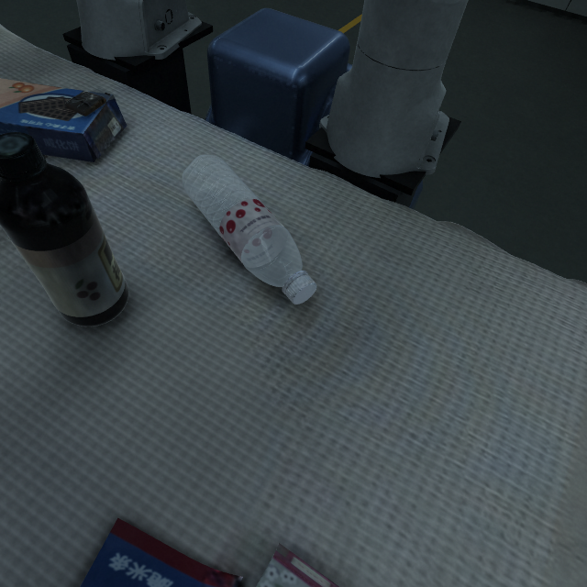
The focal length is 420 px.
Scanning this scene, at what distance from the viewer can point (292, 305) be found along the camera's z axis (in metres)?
0.45

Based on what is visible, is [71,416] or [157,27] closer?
[71,416]

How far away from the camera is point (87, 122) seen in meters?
0.53

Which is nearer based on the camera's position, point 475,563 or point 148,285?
point 475,563

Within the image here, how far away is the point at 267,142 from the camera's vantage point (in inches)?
31.65

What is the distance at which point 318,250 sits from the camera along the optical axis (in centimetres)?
49.6

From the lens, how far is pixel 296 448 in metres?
0.36

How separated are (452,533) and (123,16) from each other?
817mm

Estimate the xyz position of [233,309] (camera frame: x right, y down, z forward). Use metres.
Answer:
(-0.063, 0.017, 0.440)

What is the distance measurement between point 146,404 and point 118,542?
0.353 ft

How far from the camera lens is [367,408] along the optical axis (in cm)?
38.8

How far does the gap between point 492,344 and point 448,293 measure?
7.2 cm

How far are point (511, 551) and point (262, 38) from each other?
0.80 m

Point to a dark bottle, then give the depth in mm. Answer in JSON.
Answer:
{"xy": [60, 235], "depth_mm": 311}

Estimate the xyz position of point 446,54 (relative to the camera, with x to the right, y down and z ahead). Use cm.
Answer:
(17.6, -27.5, 47.9)

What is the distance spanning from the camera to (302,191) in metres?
0.56

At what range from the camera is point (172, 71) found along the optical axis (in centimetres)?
78.2

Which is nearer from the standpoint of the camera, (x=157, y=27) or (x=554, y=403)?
(x=554, y=403)

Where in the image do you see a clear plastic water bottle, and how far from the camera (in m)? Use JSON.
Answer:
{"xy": [225, 193], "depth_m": 0.454}
